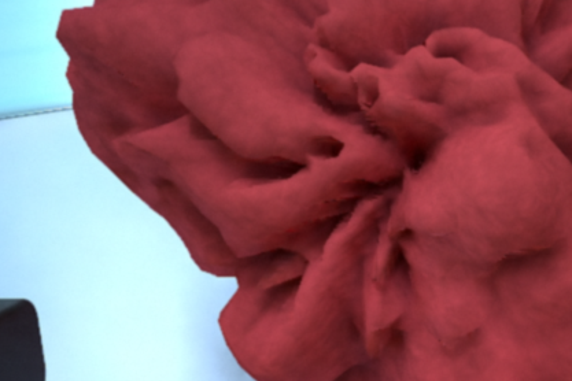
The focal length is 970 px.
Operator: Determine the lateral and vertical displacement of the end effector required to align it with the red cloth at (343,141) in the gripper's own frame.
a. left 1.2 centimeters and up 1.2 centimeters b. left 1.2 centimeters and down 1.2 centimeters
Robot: a.
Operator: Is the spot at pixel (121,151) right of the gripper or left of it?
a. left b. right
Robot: a.
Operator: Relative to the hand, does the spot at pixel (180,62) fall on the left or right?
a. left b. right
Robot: a.
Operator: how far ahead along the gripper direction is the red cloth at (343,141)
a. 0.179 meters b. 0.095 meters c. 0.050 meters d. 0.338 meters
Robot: c.
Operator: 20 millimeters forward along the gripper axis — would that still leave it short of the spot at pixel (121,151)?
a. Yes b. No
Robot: a.
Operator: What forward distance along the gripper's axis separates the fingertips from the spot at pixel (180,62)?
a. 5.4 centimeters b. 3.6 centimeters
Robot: a.
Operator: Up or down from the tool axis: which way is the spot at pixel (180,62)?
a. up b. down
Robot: a.
